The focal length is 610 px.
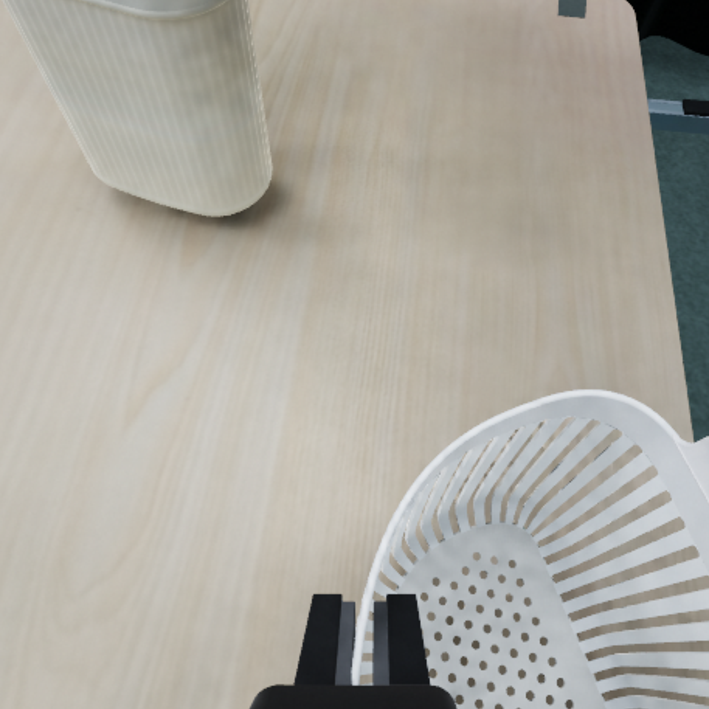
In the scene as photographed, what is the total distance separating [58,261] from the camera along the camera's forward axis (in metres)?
0.315

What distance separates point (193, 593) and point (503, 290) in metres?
0.202

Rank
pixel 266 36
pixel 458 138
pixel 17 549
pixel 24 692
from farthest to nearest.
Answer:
pixel 266 36 > pixel 458 138 > pixel 17 549 > pixel 24 692

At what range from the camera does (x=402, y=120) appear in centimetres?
36.2

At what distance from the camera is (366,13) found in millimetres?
403

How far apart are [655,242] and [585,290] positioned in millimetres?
55

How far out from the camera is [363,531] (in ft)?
0.860

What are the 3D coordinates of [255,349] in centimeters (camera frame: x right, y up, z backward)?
(-4.8, 0.3, -29.7)

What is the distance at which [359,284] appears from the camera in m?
0.313

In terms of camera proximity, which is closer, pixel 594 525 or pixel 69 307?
pixel 594 525

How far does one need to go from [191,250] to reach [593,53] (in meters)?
0.293

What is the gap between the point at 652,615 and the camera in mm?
169

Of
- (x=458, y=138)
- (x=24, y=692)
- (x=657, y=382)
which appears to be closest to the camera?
(x=24, y=692)

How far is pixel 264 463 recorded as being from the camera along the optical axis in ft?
0.898

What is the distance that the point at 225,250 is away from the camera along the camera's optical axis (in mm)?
320

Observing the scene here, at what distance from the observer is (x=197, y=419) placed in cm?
28.1

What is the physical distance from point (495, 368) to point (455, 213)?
0.310 feet

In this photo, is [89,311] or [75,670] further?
[89,311]

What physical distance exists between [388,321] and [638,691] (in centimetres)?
18.6

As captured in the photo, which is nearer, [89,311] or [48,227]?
[89,311]

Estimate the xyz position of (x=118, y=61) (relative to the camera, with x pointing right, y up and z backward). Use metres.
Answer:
(-0.089, 0.111, -0.229)

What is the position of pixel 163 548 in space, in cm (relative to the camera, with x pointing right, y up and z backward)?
(-7.8, -8.0, -25.8)

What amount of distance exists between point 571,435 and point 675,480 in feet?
0.095
